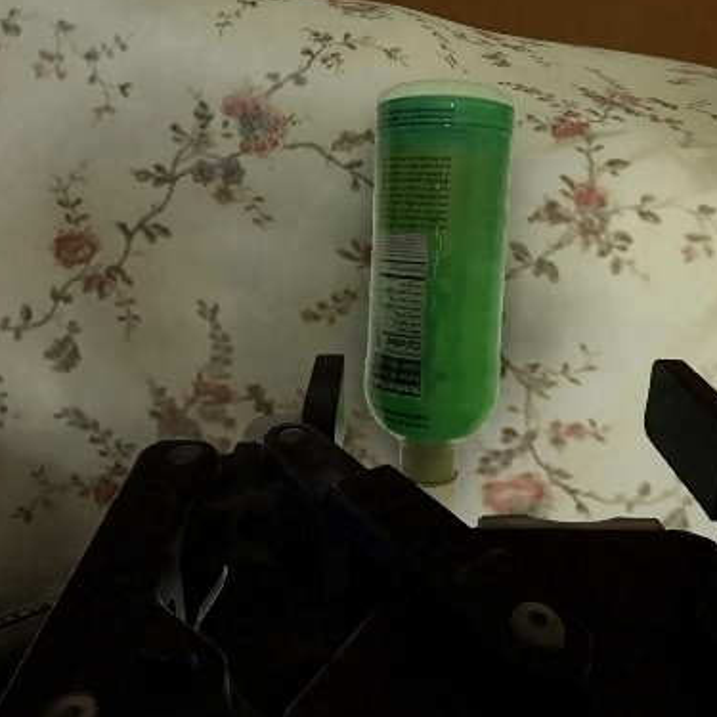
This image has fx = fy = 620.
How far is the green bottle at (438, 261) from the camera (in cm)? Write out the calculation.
Real span ≈ 18.8 cm
Edge pixels: (430, 485), (446, 78)
Span in pixels = sqrt((446 - 430)^2 + (485 - 78)^2) = 407 px
Distance = focal length * real span / span in pixels = 620 * 18.8 / 407 = 28.6 cm
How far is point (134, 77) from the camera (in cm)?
33.0
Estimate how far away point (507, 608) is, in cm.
7.3
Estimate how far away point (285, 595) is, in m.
0.266
